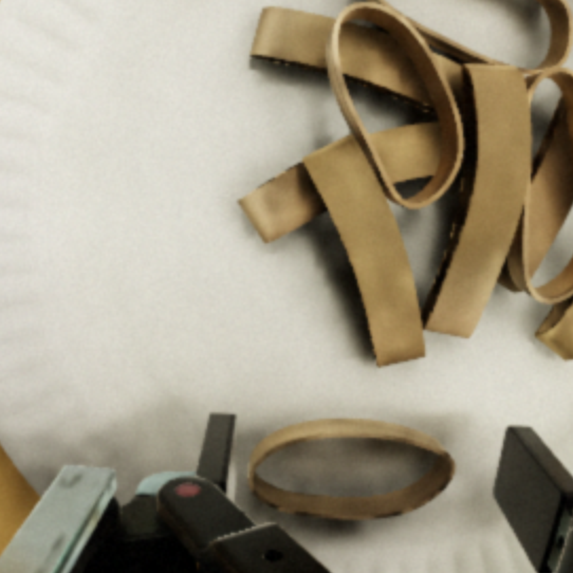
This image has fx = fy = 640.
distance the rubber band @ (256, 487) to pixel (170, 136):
0.094 metres
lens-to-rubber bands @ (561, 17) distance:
0.142 metres
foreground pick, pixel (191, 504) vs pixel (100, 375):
pixel (191, 504)
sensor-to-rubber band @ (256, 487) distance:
0.162 metres
